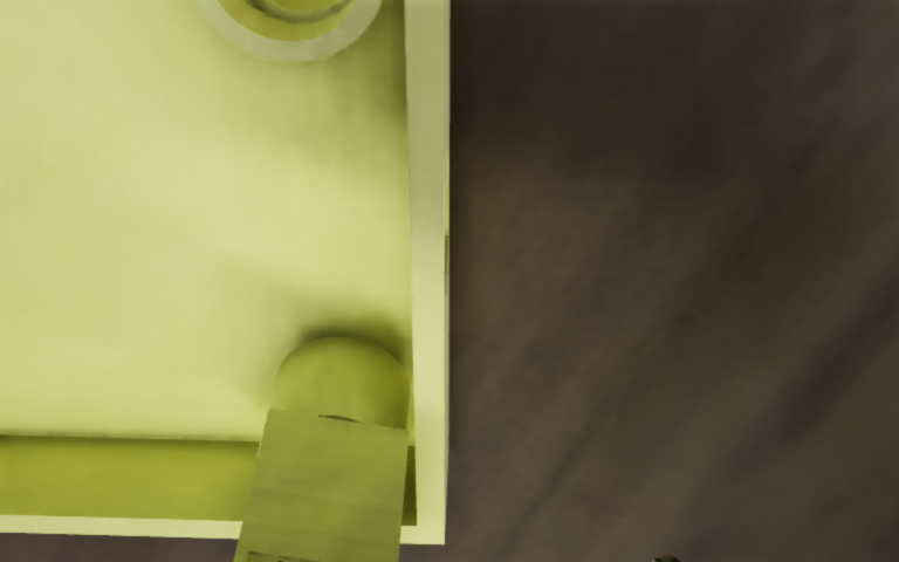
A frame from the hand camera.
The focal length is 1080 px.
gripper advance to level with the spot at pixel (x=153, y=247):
0.096m
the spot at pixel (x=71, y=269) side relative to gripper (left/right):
left
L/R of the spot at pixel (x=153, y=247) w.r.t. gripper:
left
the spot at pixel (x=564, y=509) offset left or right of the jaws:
right by 0.027m
